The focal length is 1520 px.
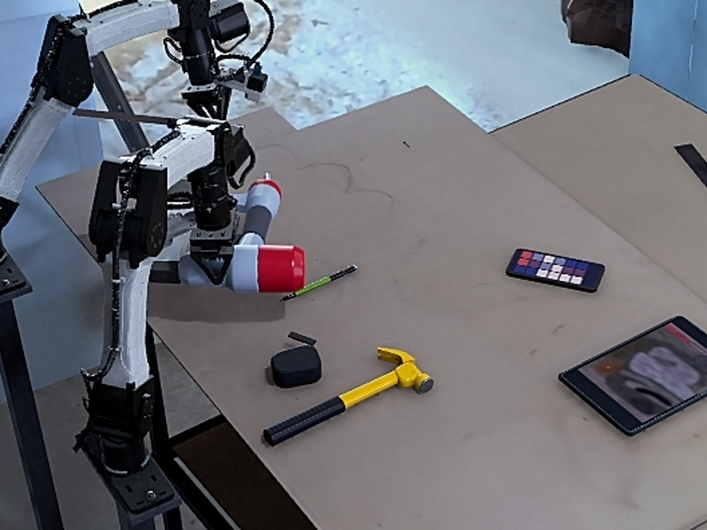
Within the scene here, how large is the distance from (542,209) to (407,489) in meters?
0.744

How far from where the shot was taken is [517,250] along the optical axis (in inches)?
104.38

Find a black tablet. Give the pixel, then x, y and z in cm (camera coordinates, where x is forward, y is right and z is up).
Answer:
[678, 347], at (242.3, 51.8, -13.1)

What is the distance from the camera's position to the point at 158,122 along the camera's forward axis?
110.34 inches

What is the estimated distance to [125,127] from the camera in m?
4.100

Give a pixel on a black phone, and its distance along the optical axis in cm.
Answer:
(549,271), 260.2 cm

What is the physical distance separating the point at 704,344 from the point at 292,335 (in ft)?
2.168

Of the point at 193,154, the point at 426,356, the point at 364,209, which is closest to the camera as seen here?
the point at 193,154

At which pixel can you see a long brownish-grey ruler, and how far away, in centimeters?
[118, 114], 283.0 centimeters

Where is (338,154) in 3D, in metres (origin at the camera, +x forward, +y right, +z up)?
(2.935, -0.030, 0.213)

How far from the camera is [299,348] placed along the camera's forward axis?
2423 millimetres

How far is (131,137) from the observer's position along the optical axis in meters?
4.114

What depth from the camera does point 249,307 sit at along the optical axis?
2.569 metres

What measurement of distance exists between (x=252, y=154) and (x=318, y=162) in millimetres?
505

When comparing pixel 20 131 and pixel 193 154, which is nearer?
pixel 193 154

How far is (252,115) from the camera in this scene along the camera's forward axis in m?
3.060

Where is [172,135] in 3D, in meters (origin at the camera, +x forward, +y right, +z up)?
(2.187, -0.260, 0.185)

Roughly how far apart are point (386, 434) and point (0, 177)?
0.813 metres

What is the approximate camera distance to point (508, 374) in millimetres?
2409

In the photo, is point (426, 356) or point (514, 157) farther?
point (514, 157)
